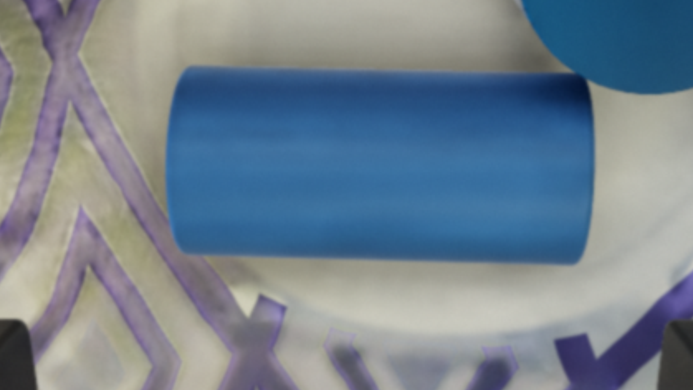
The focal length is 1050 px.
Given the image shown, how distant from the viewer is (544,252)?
0.15 metres

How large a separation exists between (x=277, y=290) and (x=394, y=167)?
44 millimetres

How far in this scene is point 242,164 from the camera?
147 millimetres

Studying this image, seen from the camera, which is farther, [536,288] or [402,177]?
[536,288]

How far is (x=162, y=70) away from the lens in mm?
168

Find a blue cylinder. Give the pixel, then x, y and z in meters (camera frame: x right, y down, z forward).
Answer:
(252,184), at (-0.013, -0.002, 0.147)

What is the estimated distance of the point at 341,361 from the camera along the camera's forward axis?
7.04 inches

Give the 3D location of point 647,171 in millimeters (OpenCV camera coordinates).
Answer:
(50, -4, 174)

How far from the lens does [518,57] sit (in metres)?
0.17

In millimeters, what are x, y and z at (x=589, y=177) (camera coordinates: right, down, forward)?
(34, -2, 144)

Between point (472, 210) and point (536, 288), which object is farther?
point (536, 288)

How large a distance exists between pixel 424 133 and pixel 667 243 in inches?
2.12

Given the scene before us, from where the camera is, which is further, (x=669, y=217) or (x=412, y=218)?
(x=669, y=217)

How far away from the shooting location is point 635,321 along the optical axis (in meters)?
0.17

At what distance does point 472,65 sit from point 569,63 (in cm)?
3.5

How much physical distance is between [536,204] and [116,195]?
65 mm

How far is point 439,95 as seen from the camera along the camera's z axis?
0.489 ft

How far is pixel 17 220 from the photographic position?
14.9 cm

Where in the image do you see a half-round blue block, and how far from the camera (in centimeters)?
(665, 37), 13.4 centimeters
